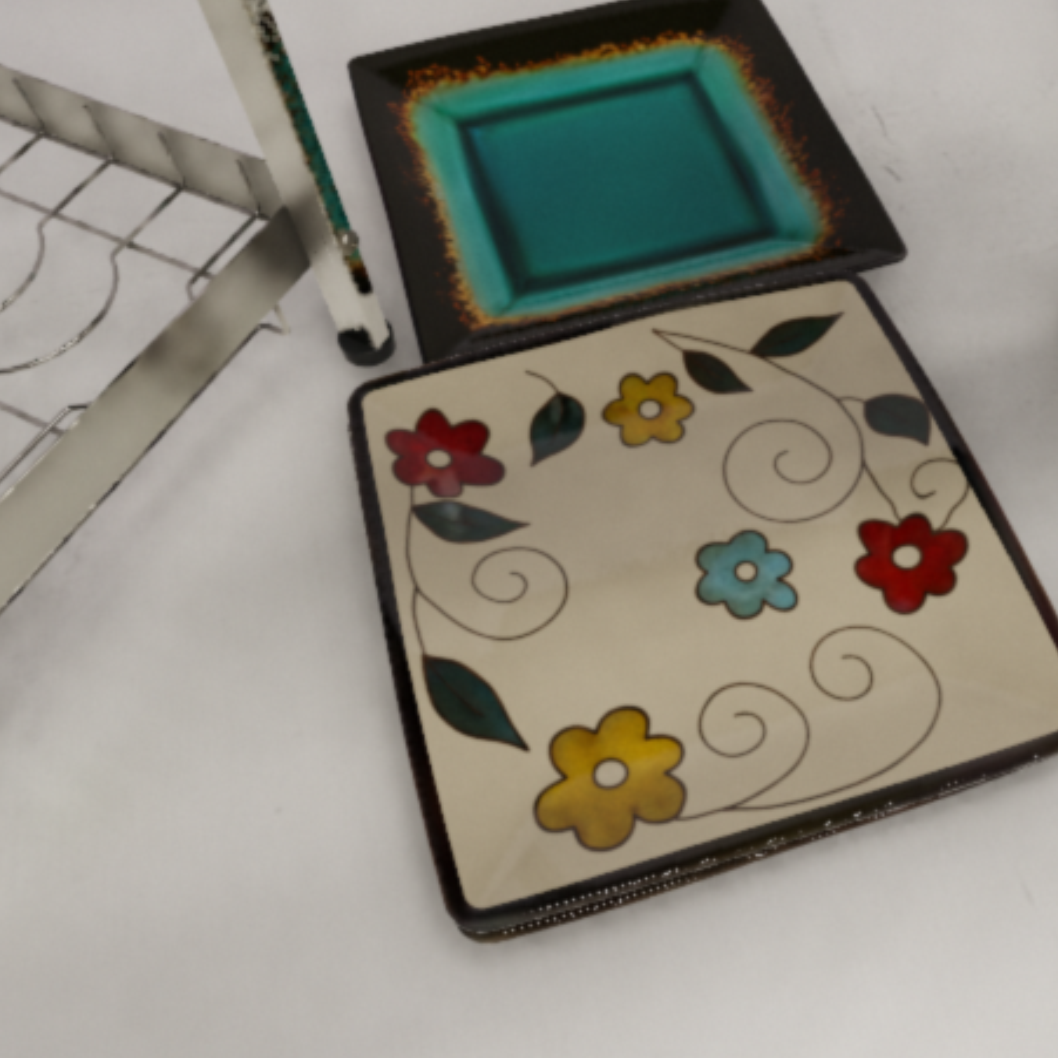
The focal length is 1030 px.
In reality, the beige square plate at (575, 679) is 22 centimeters wide.
The z-distance from the camera to the beige square plate at (575, 679) is 34 centimeters.
